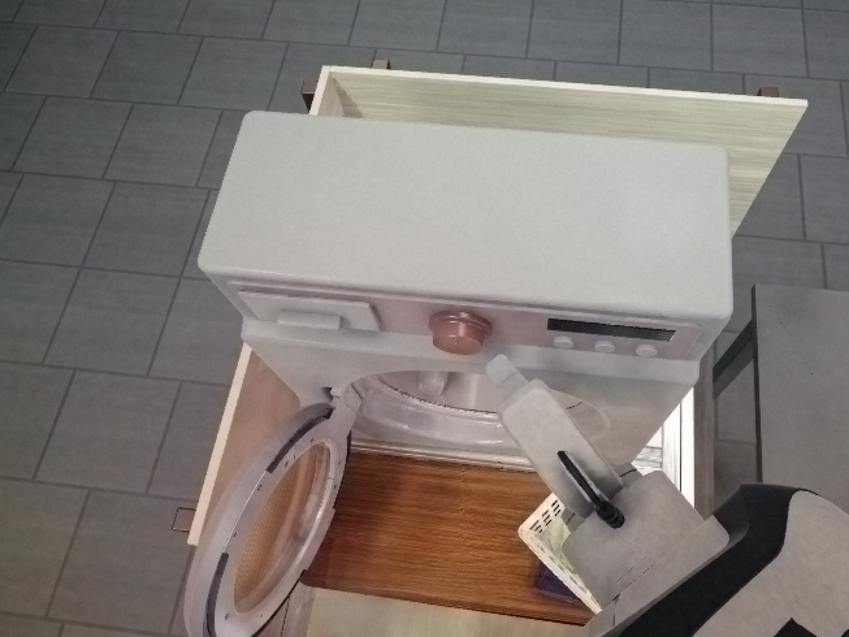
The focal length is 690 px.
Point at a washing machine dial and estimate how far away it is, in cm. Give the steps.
Pixel: (460, 329)
Edge pixels: (432, 332), (492, 332)
Span in pixels = 492 - 432 = 60 px
Real span: about 4.5 cm
Depth = focal length * real span / span in pixels = 690 * 4.5 / 60 = 51.8 cm
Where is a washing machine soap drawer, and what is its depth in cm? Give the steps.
Pixel: (307, 315)
Edge pixels: (248, 306), (376, 318)
Span in pixels = sqrt((376 - 248)^2 + (318 - 306)^2) = 129 px
Real span: about 10.1 cm
Depth = focal length * real span / span in pixels = 690 * 10.1 / 129 = 54.0 cm
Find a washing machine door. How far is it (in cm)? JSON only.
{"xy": [302, 488], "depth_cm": 69.2}
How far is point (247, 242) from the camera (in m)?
0.50
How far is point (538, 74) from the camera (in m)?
2.29
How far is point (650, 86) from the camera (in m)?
2.25
